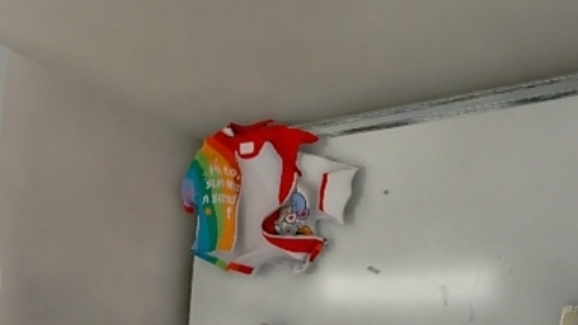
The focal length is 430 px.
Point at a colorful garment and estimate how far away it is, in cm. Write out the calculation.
Location: (240, 200)
Endpoints: (239, 272), (287, 127)
Size in the image = √((287 − 239)² + (272 − 127)²) = 153 px
Actual size ≈ 38.5 cm
Depth = focal length × actual size ÷ size in the image = 430 × 38.5 ÷ 153 = 108.2 cm
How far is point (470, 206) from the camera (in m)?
0.80
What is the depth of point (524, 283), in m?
0.68
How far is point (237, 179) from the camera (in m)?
1.12
